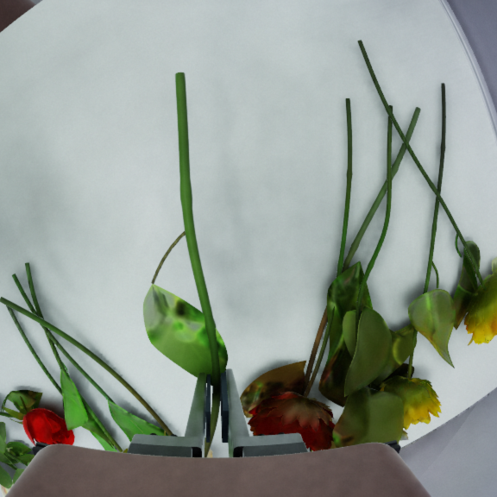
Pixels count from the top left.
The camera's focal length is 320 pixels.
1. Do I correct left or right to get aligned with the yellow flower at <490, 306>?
Right.
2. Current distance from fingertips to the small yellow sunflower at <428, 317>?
About 206 mm.
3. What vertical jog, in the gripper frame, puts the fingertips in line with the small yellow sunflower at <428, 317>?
Up by 13 mm.
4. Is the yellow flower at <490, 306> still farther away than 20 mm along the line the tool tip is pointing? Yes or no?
Yes.
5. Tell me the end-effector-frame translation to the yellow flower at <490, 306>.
Right by 260 mm, up by 23 mm, forward by 41 mm.
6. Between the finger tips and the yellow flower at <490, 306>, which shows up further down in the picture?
The finger tips.
